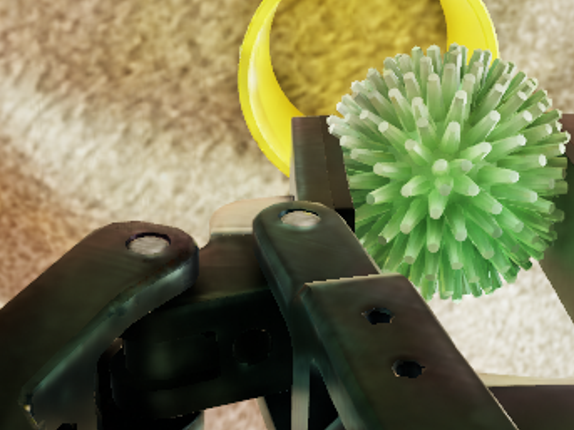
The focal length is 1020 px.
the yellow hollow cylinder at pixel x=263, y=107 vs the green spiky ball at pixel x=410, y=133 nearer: the green spiky ball
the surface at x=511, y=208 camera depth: 150 mm
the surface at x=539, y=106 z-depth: 146 mm
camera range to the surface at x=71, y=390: 99 mm
